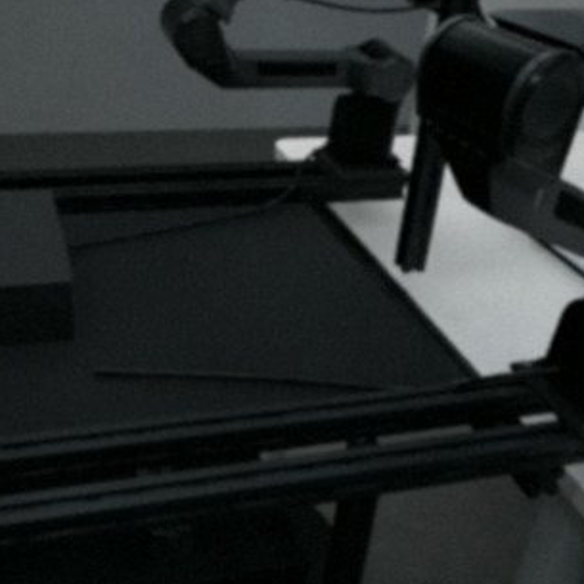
<question>Measure the spot at pixel x=215, y=577 to the spot at pixel x=381, y=288, straight line.
A) 39 cm B) 25 cm</question>
<answer>A</answer>
<question>distance from the spot at pixel x=439, y=341 to the spot at pixel x=500, y=376?
A) 32 cm B) 16 cm</question>
<answer>B</answer>
<question>Which is at less depth: the spot at pixel x=546, y=366 or the spot at pixel x=381, y=288?
A) the spot at pixel x=381, y=288 B) the spot at pixel x=546, y=366</question>
<answer>B</answer>
<question>Where along the depth axis is the spot at pixel x=79, y=447, counting from the camera?
A) 202 cm B) 116 cm C) 66 cm D) 353 cm</question>
<answer>C</answer>
